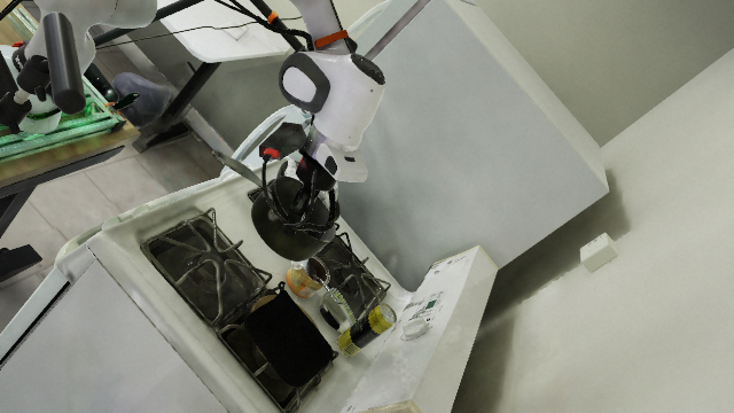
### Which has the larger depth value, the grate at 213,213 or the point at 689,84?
point at 689,84

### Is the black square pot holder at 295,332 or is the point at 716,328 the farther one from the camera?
black square pot holder at 295,332

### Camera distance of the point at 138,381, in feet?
3.5

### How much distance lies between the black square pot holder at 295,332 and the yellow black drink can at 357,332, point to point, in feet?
0.6

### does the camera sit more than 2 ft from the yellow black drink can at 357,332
Yes

